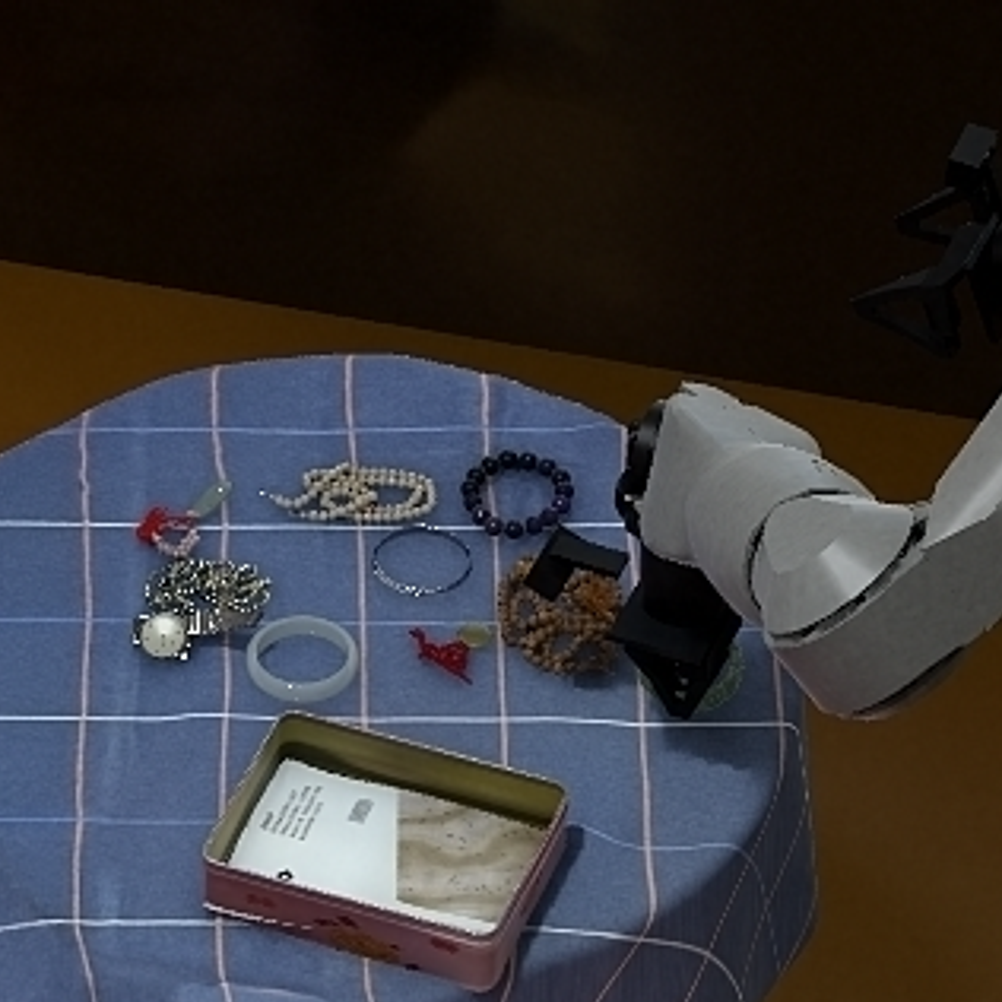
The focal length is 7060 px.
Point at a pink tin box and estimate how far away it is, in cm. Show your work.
Pixel: (325, 740)
Opposite edges: (228, 801), (542, 893)
Size in pixels = √((542 - 228)² + (893 - 801)²) = 327 px
True size ≈ 21.3 cm
Distance = focal length · true size / size in pixels = 7060 · 21.3 / 327 = 459.9 cm
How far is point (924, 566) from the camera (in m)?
3.994
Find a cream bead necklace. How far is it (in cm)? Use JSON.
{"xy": [404, 512], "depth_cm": 479.7}
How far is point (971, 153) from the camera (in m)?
4.835
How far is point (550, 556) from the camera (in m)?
4.567
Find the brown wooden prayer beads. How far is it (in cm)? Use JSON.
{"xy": [588, 594], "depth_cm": 471.5}
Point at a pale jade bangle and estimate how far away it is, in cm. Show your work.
Pixel: (337, 680)
Opposite edges: (244, 659), (358, 659)
Size in pixels = 358 - 244 = 114 px
True size ≈ 7.5 cm
Distance = focal length · true size / size in pixels = 7060 · 7.5 / 114 = 464.5 cm
